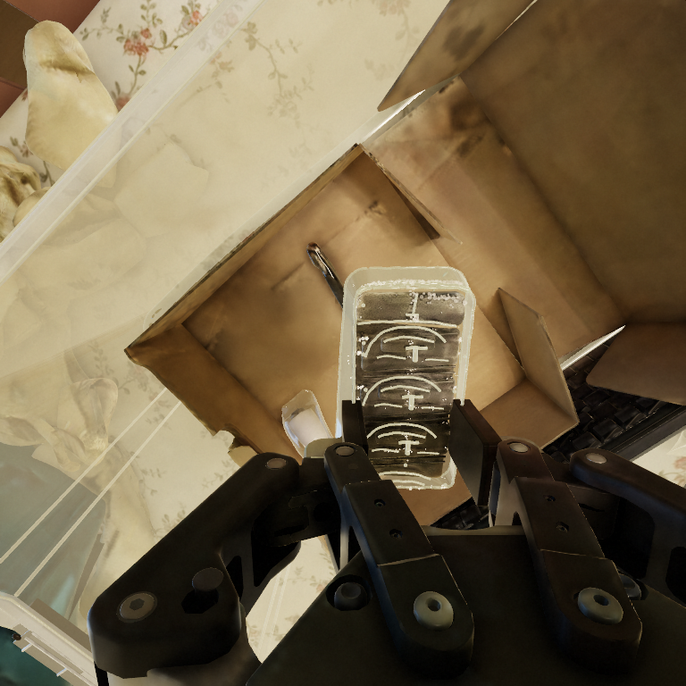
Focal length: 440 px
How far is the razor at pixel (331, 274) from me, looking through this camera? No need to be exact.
41 centimeters.
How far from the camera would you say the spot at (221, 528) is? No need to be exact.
9 centimeters.
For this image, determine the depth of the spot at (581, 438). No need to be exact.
36 centimeters.
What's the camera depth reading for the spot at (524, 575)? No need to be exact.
8 centimeters.
